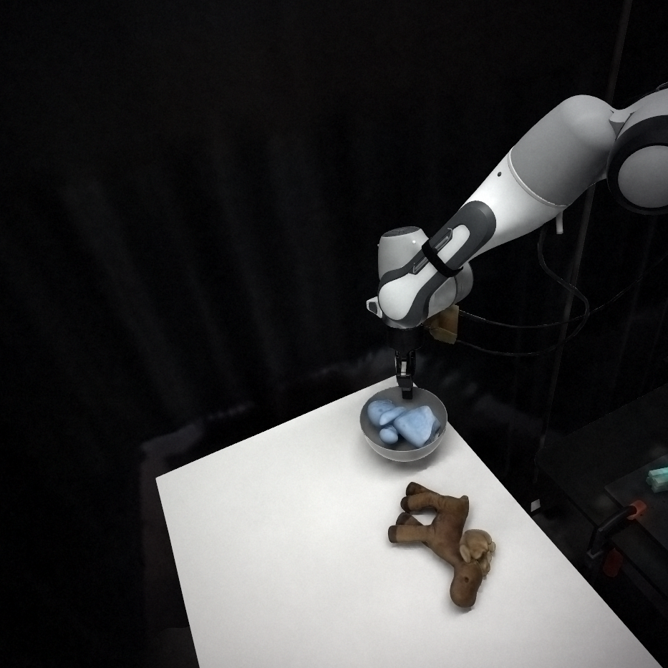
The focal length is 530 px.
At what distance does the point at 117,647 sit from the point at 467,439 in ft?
4.442

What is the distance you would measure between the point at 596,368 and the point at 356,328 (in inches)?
42.06

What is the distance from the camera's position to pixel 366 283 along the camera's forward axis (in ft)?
4.412

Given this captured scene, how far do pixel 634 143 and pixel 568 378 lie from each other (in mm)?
1514

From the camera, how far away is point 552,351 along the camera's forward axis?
71.72 inches

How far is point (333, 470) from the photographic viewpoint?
1.070 metres

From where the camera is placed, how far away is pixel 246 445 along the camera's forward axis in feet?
3.780

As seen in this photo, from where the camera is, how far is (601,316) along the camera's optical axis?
176.8cm

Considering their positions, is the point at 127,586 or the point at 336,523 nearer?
the point at 336,523

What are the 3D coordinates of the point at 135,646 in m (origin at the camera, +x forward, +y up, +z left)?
(1.778, -1.040, 0.659)

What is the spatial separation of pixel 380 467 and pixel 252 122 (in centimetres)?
71.5

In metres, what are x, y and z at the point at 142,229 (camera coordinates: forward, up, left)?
(1.053, 0.207, 0.379)

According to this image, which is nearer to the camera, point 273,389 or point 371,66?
point 371,66

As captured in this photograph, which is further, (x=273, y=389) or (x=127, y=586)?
(x=127, y=586)

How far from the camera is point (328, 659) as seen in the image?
0.804 meters

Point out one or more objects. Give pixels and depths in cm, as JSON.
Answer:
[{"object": "brown deer", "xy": [472, 565], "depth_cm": 82.8}, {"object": "light blue plush toy", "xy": [415, 429], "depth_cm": 99.7}]

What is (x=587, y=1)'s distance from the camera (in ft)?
3.665

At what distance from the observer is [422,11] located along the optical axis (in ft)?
3.292
